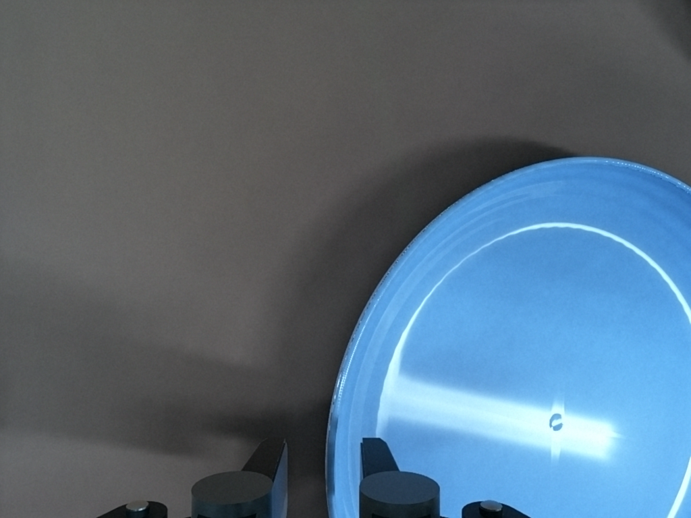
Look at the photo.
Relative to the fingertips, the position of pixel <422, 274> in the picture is higher.
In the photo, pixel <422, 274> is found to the right of the gripper.
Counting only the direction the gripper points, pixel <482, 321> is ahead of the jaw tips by 47 millimeters.
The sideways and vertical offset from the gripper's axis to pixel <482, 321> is 58 millimeters to the right and 39 millimeters up.
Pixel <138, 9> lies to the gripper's left.
